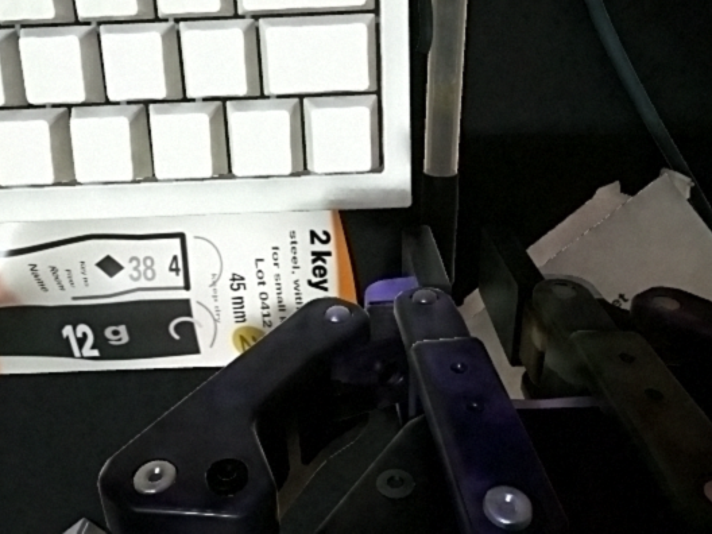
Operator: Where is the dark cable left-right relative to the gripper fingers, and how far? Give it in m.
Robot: 0.059 m to the right
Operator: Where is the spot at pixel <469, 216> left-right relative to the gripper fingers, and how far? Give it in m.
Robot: 0.010 m to the right
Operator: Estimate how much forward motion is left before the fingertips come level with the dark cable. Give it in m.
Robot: 0.021 m
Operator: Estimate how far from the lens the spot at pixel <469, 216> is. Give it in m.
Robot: 0.194 m
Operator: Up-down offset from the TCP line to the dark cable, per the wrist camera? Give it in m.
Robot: 0.037 m up
